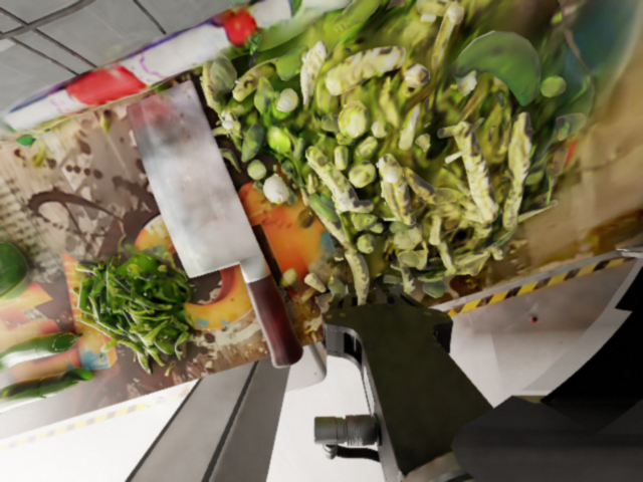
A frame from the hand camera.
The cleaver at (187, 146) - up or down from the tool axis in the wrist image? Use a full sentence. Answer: In the wrist camera image, pointing straight at the cleaver requires the gripper to move up.
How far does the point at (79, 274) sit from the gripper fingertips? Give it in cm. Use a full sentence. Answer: The straight-line distance between the gripper tips and the point at (79, 274) is 32.6 cm.
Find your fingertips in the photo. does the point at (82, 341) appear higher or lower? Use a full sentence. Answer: The point at (82, 341) is lower in the photo.
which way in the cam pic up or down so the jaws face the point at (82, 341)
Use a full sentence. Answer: To aim directly at the point at (82, 341), the end effector must shift, in its own camera frame, down.
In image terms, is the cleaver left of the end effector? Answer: Yes.
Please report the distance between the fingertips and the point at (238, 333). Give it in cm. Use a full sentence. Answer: The separation between the fingertips and the point at (238, 333) measures 16.2 cm.
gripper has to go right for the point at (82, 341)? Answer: No.
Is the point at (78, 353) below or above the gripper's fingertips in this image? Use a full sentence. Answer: The point at (78, 353) appears below the gripper's fingertips in the image.
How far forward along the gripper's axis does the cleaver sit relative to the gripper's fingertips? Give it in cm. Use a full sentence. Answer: For the fingertips to be even with the cleaver, the arm must advance 1.1 cm.
